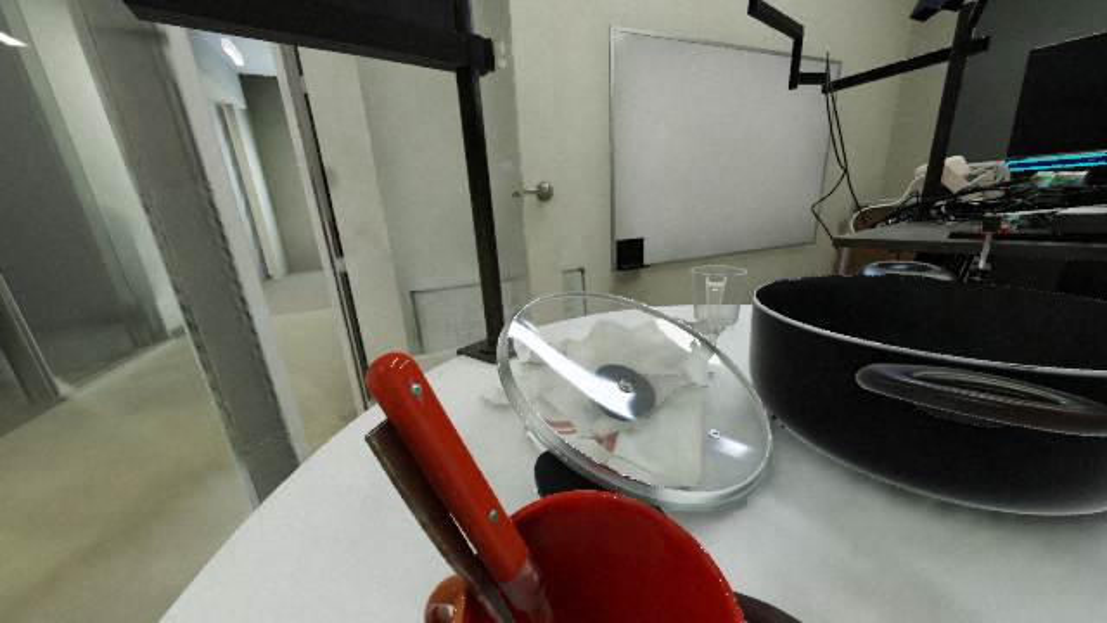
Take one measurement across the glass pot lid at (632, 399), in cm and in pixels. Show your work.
Physical size ~ 22.4 cm
Endpoints: (500, 333), (769, 468)
Size in pixels = sqrt((769 - 500)**2 + (468 - 333)**2) = 301 px
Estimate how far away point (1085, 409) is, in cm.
13.9
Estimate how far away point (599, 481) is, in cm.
21.7
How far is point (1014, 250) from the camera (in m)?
0.523
